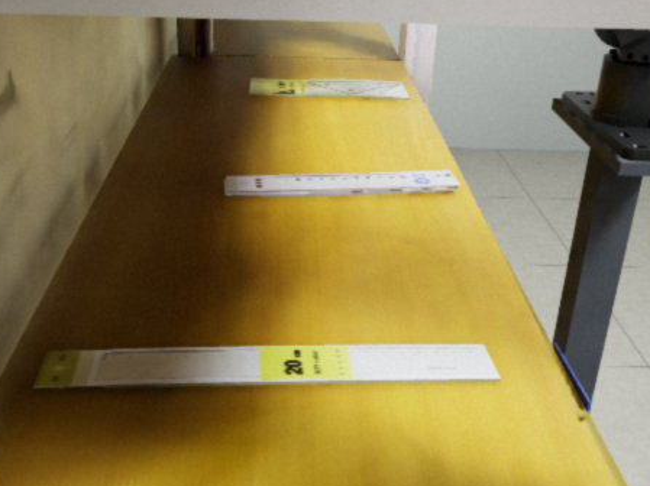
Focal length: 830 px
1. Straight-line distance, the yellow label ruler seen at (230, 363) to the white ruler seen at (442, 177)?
around 33.1 cm
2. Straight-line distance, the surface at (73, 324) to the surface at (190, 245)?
around 12.7 cm
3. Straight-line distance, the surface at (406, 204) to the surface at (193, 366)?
around 28.8 cm
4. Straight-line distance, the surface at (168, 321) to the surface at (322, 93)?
around 53.1 cm
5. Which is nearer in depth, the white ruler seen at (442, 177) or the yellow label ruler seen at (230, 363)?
the yellow label ruler
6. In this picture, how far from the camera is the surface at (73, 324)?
around 48.9 cm
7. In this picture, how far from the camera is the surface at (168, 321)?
around 49.7 cm
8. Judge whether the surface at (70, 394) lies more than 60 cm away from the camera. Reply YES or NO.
NO
